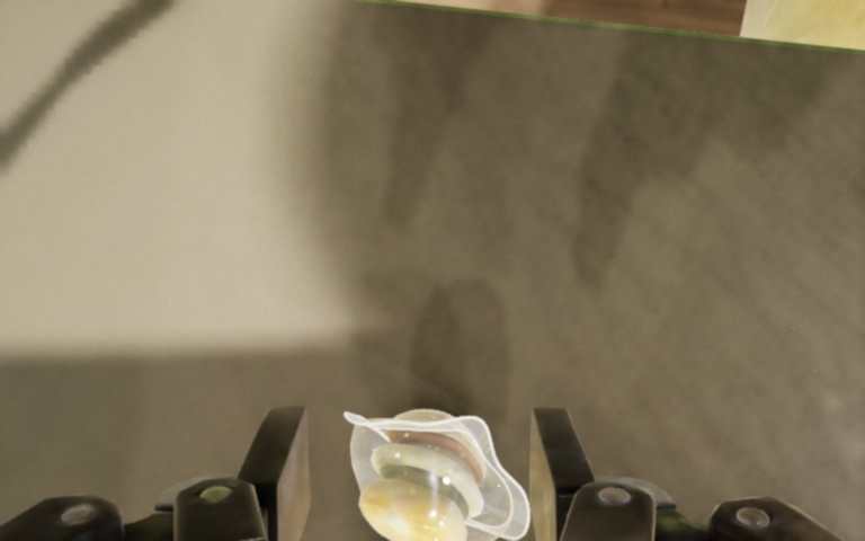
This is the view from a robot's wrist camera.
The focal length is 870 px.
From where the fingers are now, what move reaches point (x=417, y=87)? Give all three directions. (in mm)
It needs 1 mm to the left, 72 mm up and 76 mm forward.

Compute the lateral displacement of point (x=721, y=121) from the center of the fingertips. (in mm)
Roughly 74 mm to the right for point (x=721, y=121).

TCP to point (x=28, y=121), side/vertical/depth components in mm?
Should be 121 mm to the left, 62 mm up and 105 mm forward.

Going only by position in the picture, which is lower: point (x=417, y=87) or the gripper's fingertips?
The gripper's fingertips are lower in the picture.

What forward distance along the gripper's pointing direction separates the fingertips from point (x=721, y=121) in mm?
It's 52 mm.

